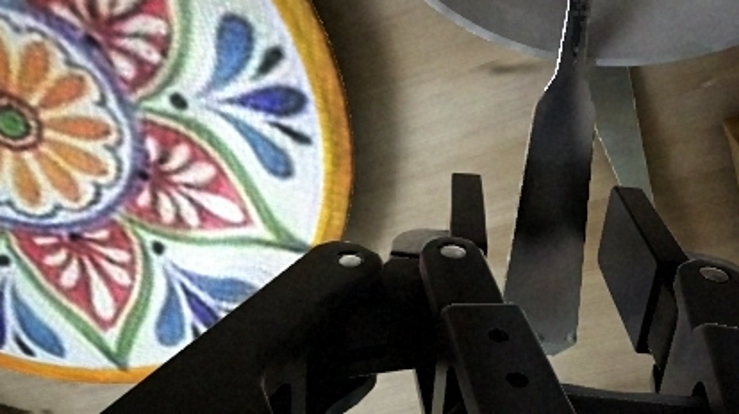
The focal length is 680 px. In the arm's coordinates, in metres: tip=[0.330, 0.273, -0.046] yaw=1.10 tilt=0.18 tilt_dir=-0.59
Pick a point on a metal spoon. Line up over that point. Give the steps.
Metal spoon: at (556, 240)
Going straight down, the gripper lands at: (534, 192)
Offset right in the picture ≈ 0.007 m
Offset up in the picture ≈ -0.011 m
Picture right, in the arm's axes = (cos(yaw), sin(yaw)) = (cos(1.10), sin(1.10)) = (0.454, 0.891)
Picture up, in the arm's axes = (-sin(yaw), cos(yaw)) = (-0.891, 0.454)
Move = offset right · picture right + offset up · picture up = 0.007 · (0.454, 0.891) + (-0.011) · (-0.891, 0.454) = (0.013, 0.001) m
New position = tip + move = (0.330, 0.273) + (0.013, 0.001) = (0.343, 0.274) m
Distance to move = √(0.013² + 0.001²) = 0.013 m
Lined up already (within 0.02 m)? 0.013 < 0.02, so yes
